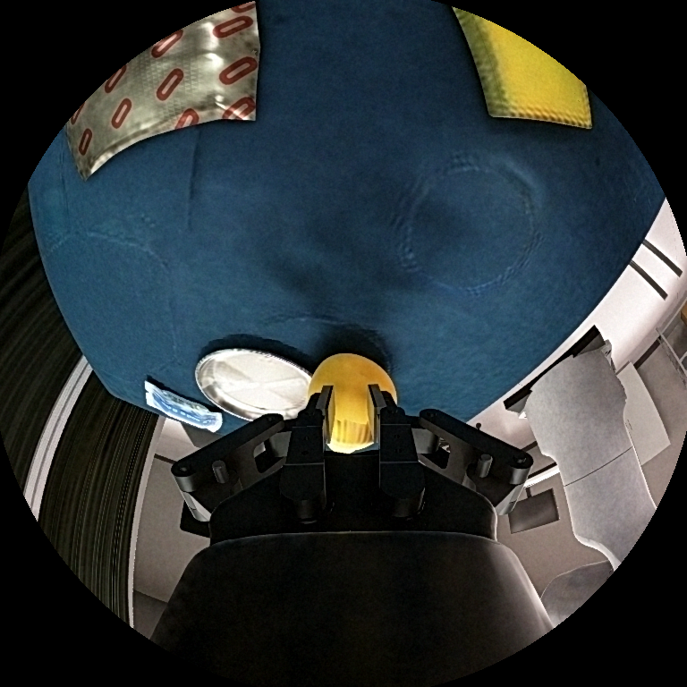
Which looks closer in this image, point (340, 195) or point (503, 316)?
point (340, 195)

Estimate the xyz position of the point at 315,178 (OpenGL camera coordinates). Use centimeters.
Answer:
(-1.5, 8.9, -11.0)

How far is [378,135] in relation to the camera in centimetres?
9.2

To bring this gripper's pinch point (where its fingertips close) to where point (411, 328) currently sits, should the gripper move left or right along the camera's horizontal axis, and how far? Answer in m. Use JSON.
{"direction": "right", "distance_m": 0.049}

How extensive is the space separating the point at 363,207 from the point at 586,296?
0.236 m

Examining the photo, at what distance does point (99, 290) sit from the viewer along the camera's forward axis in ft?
0.487

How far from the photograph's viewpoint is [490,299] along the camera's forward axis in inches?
6.56

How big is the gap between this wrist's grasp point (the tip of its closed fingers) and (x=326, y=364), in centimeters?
4.0

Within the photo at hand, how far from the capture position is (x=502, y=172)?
0.320 ft

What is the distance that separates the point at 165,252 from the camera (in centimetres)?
13.4

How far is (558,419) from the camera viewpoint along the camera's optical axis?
20.5cm

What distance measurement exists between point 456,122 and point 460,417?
0.341 meters

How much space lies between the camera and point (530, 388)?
25.6 cm

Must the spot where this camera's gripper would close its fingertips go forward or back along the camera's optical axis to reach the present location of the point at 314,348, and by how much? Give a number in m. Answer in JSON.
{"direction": "forward", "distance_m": 0.056}

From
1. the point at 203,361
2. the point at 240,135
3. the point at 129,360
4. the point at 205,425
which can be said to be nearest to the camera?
the point at 240,135

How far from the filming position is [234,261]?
14.6 cm

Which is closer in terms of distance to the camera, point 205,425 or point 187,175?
point 187,175

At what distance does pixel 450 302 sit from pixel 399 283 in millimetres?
45

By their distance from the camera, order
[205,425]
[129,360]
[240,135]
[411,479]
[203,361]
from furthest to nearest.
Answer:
[205,425], [129,360], [203,361], [240,135], [411,479]

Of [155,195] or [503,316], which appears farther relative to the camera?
[503,316]

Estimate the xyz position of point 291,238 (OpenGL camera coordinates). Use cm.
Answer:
(-3.2, 6.4, -13.6)

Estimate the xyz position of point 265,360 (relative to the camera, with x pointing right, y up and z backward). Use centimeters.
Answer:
(-7.2, -1.6, -21.8)

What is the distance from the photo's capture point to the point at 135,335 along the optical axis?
19.4 centimetres

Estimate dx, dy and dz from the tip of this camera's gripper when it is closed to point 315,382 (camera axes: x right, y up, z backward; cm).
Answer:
(-2.5, 0.9, -2.5)

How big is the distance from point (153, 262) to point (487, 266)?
24.6 cm

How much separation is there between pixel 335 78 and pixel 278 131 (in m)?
0.041

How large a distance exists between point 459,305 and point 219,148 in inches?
7.61
